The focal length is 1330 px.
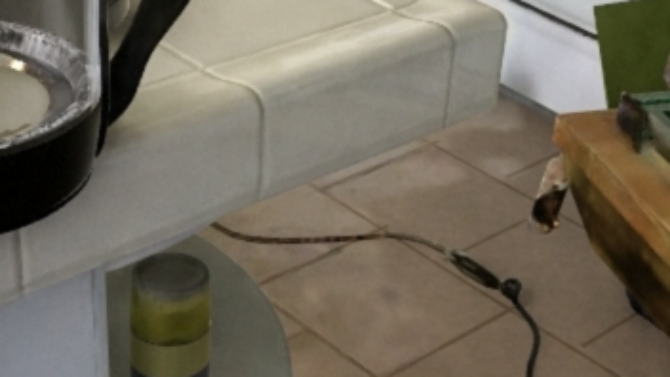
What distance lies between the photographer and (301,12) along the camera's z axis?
2.760 feet

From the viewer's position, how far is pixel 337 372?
6.586ft

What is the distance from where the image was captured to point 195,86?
2.431 ft

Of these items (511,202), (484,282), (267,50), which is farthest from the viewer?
(511,202)

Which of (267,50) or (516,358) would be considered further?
(516,358)

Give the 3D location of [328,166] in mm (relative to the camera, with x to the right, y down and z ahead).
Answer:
(-4, -13, 788)

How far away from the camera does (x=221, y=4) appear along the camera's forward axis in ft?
2.767

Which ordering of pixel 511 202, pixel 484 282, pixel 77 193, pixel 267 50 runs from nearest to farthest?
pixel 77 193 → pixel 267 50 → pixel 484 282 → pixel 511 202

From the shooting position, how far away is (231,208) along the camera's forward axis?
745 mm

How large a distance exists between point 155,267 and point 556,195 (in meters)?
0.485

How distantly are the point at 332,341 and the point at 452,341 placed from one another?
190 millimetres

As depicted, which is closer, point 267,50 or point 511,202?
point 267,50

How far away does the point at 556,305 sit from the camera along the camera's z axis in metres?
2.196

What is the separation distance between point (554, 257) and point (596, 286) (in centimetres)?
10.1

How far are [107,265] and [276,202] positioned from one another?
170.6 centimetres

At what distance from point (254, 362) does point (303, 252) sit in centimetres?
124.1

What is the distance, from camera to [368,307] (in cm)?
215.7

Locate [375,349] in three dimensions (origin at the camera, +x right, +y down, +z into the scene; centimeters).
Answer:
(6.4, 25.0, 206.2)

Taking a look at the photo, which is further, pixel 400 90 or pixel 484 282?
pixel 484 282

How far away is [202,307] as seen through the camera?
0.882m

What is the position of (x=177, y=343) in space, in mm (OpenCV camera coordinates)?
(-105, 103, 882)

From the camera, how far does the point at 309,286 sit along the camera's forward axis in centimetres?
219.8

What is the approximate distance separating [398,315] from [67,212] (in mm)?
1512
